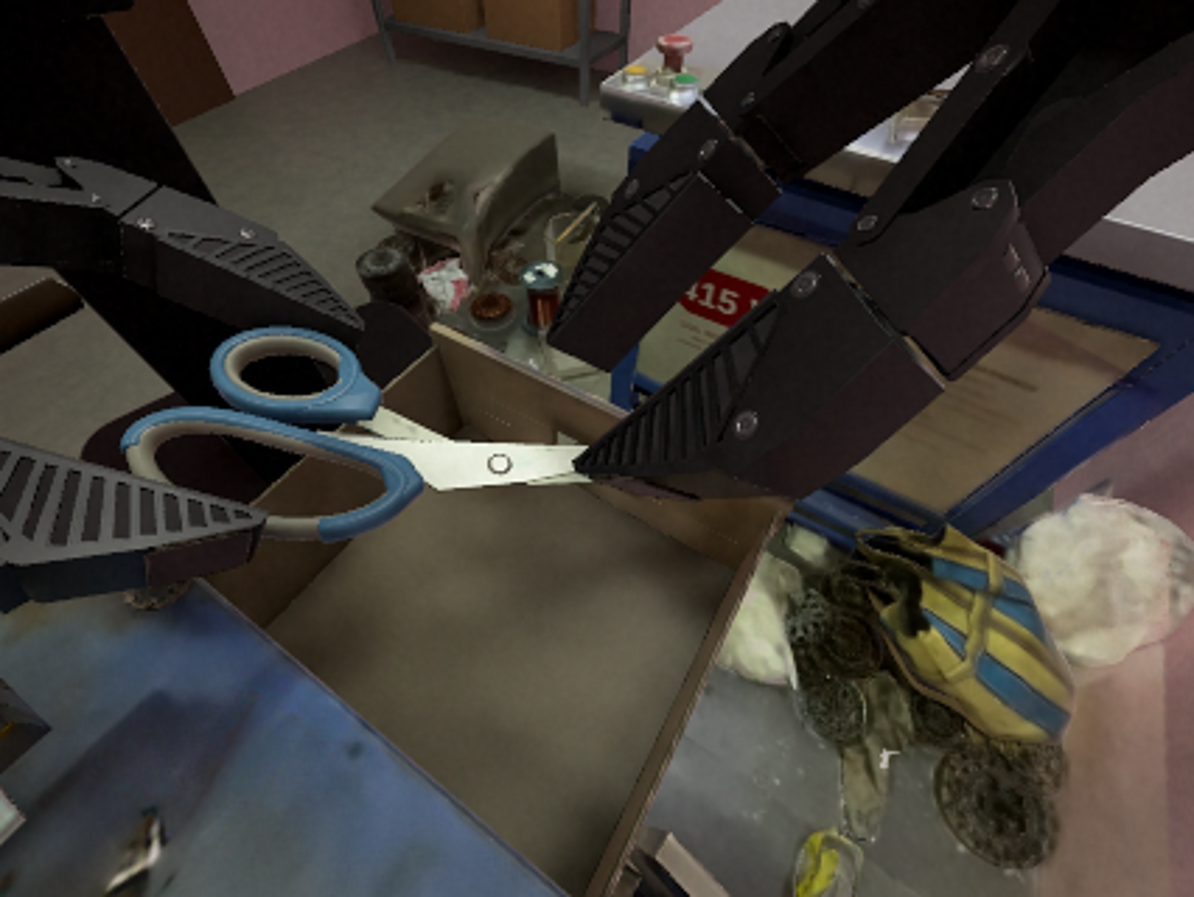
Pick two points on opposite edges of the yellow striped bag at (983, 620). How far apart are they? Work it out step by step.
True size ≈ 20.6 cm
Edge pixels: (905, 672), (1028, 591)
Apparent size = √((1028 − 905)² + (672 − 591)²) = 147 px
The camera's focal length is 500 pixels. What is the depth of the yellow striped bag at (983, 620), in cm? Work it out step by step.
Depth = focal length × true size ÷ apparent size = 500 × 20.6 ÷ 147 = 70.1 cm
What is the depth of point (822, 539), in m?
1.00
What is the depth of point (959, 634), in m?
0.69
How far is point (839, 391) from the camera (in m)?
0.08
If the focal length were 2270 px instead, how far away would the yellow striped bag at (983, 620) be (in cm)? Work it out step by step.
Depth = focal length × true size ÷ apparent size = 2270 × 20.6 ÷ 147 = 318.1 cm
